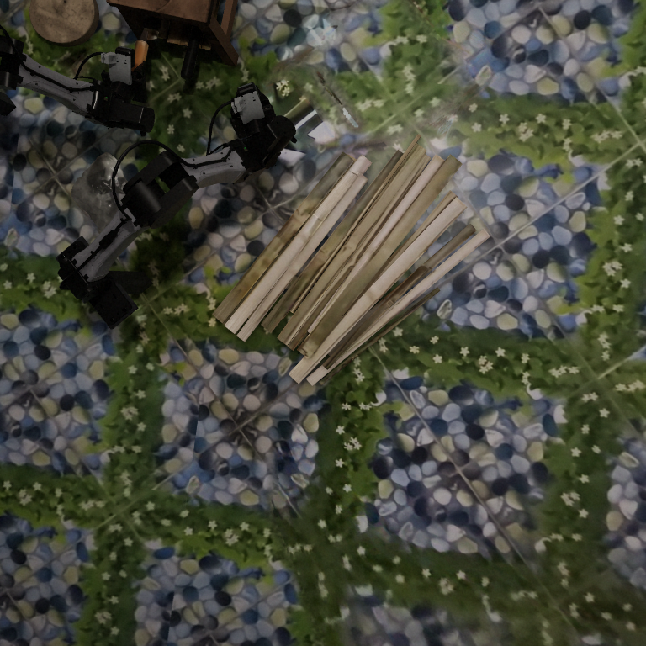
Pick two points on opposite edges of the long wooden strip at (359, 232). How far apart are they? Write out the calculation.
True size ~ 62.9 cm
Edges: (281, 341), (422, 146)
Size in the image = sqrt((422 - 281)**2 + (341 - 146)**2) = 241 px
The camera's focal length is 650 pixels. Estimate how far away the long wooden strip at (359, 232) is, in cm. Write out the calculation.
Depth = focal length * true size / size in the image = 650 * 62.9 / 241 = 169.6 cm
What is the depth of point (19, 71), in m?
1.247
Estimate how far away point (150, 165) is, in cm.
121.5
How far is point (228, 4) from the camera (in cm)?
163.1
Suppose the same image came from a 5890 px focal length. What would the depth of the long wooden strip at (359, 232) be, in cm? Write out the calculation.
Depth = focal length * true size / size in the image = 5890 * 62.9 / 241 = 1537.3 cm
